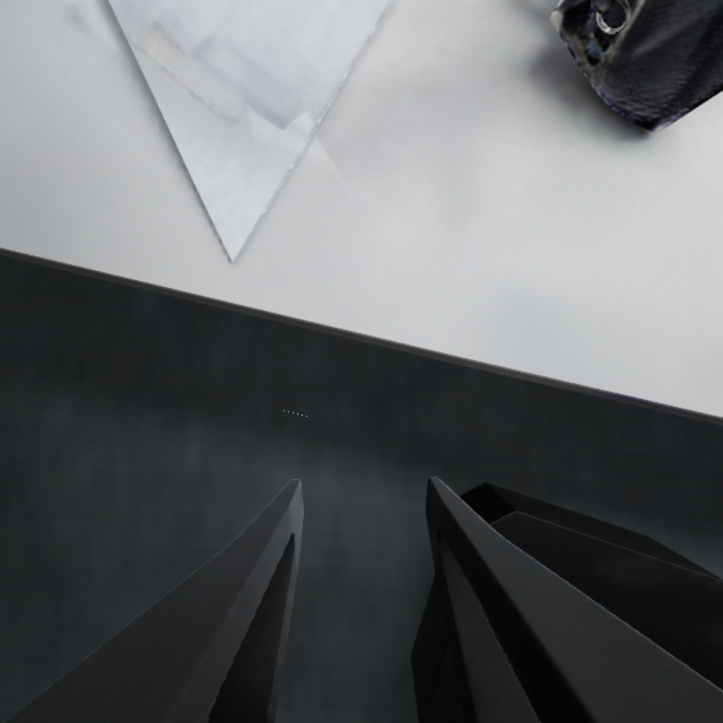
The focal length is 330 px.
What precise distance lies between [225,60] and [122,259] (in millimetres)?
213

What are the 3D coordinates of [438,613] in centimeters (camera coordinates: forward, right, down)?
(85.1, 20.0, 65.3)

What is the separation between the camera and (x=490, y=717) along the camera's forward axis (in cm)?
6.8

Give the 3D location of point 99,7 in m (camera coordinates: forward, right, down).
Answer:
(0.339, -0.269, -0.365)

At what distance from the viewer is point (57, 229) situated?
0.328 m

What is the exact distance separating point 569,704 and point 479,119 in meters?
0.399

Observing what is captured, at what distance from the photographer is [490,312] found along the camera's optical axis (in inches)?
12.06

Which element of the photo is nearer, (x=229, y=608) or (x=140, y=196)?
(x=229, y=608)

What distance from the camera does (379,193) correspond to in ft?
1.038

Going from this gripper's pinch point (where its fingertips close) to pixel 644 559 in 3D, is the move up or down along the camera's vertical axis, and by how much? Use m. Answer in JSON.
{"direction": "down", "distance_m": 0.407}

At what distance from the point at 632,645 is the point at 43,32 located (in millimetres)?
602

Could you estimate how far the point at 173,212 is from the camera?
324 mm

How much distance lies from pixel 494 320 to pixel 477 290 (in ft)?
0.104

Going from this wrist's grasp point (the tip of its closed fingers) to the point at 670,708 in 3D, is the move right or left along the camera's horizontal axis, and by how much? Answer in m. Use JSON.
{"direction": "right", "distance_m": 0.032}

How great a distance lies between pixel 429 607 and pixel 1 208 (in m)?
1.173

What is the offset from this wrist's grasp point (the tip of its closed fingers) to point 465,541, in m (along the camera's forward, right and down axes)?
(-0.035, 0.021, -0.004)

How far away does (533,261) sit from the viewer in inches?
12.09

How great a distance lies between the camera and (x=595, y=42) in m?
0.274

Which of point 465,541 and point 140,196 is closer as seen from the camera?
point 465,541

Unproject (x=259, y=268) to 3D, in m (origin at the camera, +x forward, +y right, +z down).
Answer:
(0.317, -0.099, -0.090)

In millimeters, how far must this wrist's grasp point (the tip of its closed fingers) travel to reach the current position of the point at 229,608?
58

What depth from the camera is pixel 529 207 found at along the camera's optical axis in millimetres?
310

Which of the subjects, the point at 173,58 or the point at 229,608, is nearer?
the point at 229,608

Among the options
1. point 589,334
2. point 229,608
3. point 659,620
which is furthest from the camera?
point 659,620

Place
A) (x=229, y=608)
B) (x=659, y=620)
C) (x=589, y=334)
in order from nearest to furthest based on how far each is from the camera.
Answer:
(x=229, y=608) → (x=589, y=334) → (x=659, y=620)

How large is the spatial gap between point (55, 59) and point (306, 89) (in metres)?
0.266

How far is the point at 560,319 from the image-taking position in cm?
30.3
